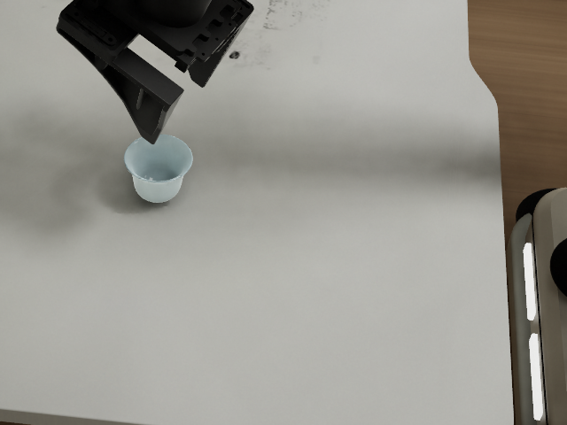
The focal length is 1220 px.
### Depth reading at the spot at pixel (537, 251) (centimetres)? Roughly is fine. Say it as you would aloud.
One hundred eighty centimetres

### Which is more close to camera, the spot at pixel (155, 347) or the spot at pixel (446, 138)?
The spot at pixel (155, 347)

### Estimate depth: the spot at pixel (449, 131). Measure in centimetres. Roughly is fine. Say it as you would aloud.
One hundred eleven centimetres

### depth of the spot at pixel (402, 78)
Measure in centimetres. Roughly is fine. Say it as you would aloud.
One hundred fifteen centimetres

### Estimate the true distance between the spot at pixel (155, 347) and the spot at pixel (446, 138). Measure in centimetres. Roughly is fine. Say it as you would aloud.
Thirty-four centimetres

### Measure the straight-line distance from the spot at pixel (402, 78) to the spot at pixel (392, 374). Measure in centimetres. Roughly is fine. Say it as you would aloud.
Thirty-four centimetres

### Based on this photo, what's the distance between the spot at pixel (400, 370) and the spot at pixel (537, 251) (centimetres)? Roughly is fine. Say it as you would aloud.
Ninety-two centimetres

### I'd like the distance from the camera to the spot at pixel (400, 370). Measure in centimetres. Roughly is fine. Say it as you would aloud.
Ninety-three centimetres

